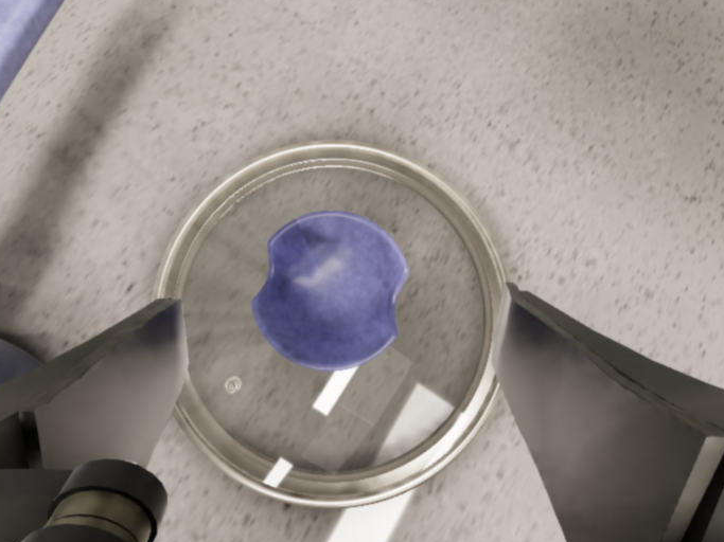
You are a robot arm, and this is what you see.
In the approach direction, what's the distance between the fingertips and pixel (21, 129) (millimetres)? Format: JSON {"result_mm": 144}
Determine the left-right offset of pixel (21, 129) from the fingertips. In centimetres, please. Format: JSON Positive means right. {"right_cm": -17.4}
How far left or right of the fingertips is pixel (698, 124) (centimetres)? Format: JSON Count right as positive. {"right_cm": 20.1}
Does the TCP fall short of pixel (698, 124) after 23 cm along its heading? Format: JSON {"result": false}
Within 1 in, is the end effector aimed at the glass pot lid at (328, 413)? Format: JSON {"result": false}
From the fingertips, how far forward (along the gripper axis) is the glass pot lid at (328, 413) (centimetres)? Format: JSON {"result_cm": 3.6}
